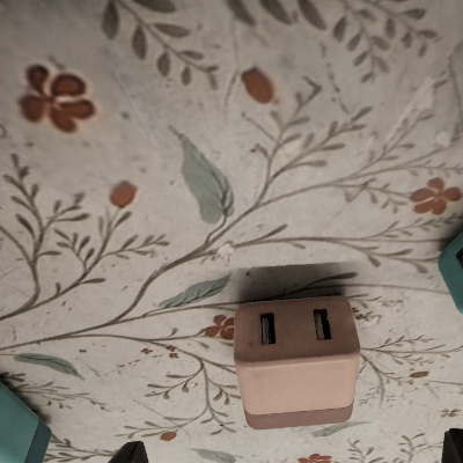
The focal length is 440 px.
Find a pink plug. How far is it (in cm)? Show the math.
Position in the image: (293, 376)
Endpoints: (235, 367), (359, 357)
Span in pixels = sqrt((359 - 235)**2 + (367 - 357)**2) = 124 px
Actual span ~ 3.9 cm
Depth = focal length * actual span / span in pixels = 440 * 3.9 / 124 = 13.8 cm
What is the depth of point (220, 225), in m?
0.133
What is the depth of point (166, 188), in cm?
12.3
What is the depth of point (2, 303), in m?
0.149
